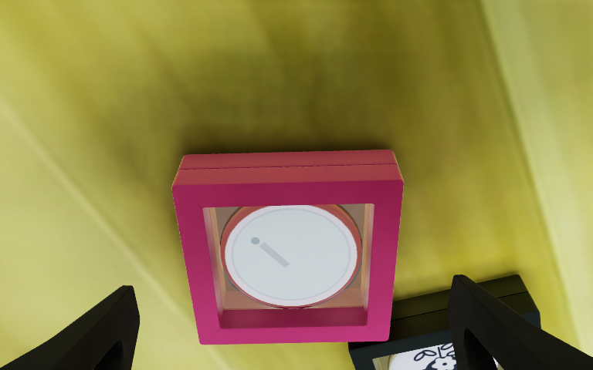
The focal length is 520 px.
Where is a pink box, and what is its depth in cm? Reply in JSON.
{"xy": [250, 294], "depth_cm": 18.1}
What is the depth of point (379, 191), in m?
0.151
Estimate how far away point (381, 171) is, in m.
0.153
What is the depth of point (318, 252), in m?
0.172
